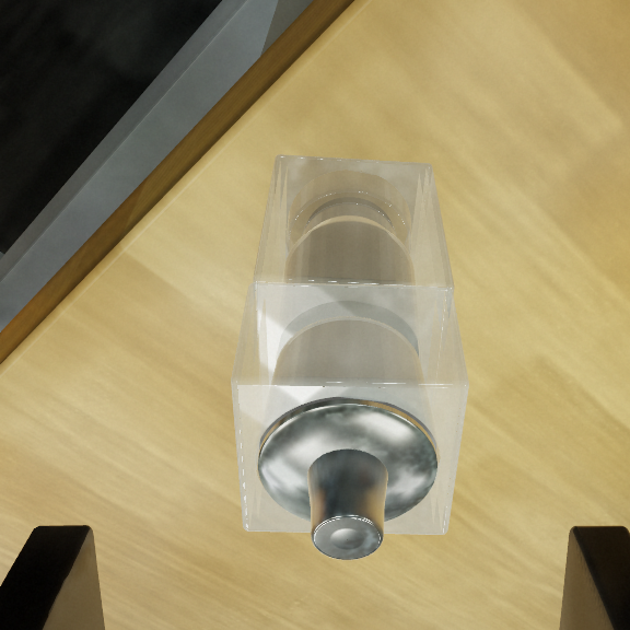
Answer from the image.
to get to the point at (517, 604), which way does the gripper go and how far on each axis 6.3 cm right, 13.2 cm down, 13.5 cm forward.
